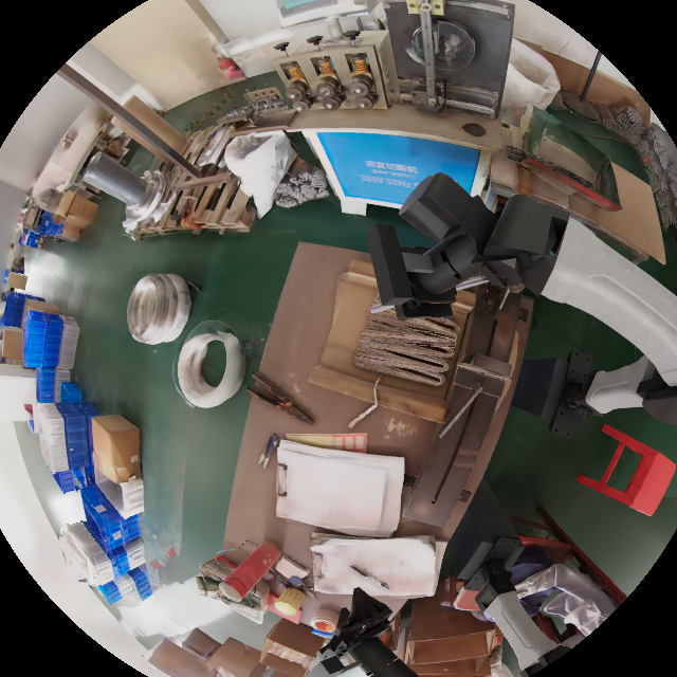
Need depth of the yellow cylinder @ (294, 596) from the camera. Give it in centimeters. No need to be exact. Approximately 53 centimeters.
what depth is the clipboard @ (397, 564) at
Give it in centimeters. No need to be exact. Approximately 48 centimeters.
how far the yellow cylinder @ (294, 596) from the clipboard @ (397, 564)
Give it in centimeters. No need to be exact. Looks like 35 centimeters.
